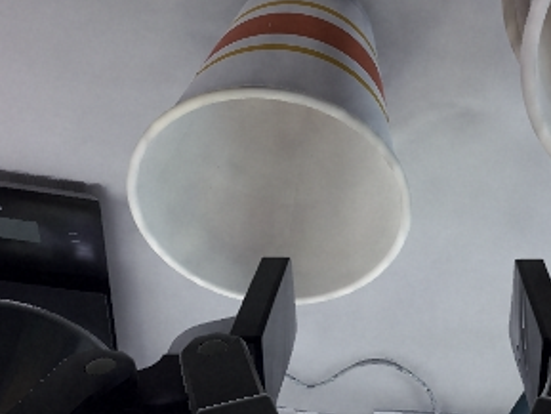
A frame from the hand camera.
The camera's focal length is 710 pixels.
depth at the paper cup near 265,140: 31 cm.
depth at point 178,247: 25 cm.
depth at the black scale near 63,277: 41 cm.
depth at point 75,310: 41 cm.
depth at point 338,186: 28 cm.
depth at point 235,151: 29 cm.
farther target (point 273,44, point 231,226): Point 231,226.
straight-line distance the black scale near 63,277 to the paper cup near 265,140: 16 cm.
